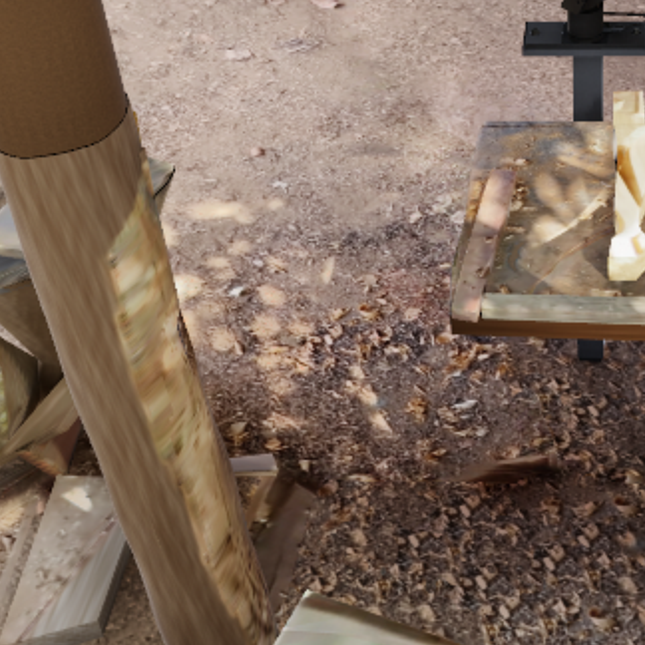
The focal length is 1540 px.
Q1. quick q: the large leg blank @ (626, 148) under 20 ft from the cam? Answer in JSON.
A1. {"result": true}

Q2. quick q: the surface at (582, 52) under 20 ft from the cam? Answer in JSON.
A2. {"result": true}

Q3. Is the surface at (14, 82) at a shallower depth than the surface at (626, 192)? Answer in JSON.
A3. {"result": true}

Q4. Depth of the surface at (64, 56) from the viewer in feet? Answer in JSON.
A4. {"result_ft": 6.1}

Q5. Which is nearer in depth, the surface at (606, 44) or the surface at (40, 74)? Answer in JSON.
A5. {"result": "surface at (40, 74)"}

Q6. Estimate depth: the surface at (570, 4). Measure in feet. Answer in JSON.
A6. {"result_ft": 8.6}

Q7. Straight-line distance, the large leg blank @ (626, 148) to the surface at (64, 56) in feet? Answer in JSON.
A7. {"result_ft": 3.0}

